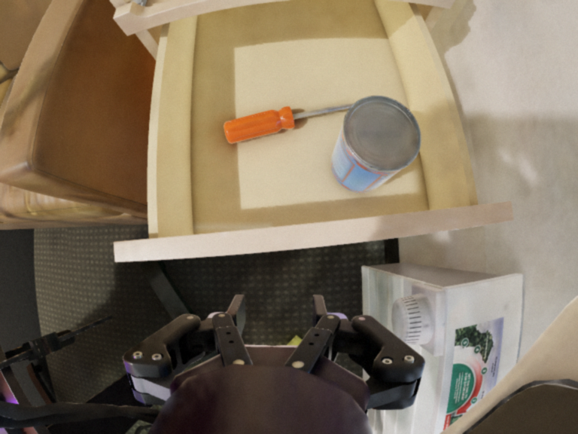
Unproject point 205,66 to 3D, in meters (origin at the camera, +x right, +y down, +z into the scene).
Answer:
(-0.127, -0.227, 0.370)

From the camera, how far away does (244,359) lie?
10.6 cm

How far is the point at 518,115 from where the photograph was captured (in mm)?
257

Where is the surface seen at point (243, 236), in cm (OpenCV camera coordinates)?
(-3.6, 1.5, 22.2)

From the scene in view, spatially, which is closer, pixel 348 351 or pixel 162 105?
pixel 348 351

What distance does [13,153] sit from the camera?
21.1 centimetres

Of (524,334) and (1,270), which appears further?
(1,270)

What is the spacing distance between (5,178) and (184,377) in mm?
348

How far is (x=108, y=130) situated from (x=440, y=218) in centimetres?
45.6

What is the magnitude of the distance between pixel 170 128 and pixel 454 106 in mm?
319

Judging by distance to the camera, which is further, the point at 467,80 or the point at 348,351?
the point at 467,80

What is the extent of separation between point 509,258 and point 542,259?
0.065 m

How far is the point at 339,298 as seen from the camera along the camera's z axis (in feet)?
2.845

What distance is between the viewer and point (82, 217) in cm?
55.7

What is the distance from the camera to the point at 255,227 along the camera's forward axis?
1.128 feet

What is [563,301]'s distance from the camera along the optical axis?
0.632 ft

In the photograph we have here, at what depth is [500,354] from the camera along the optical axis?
0.835 feet
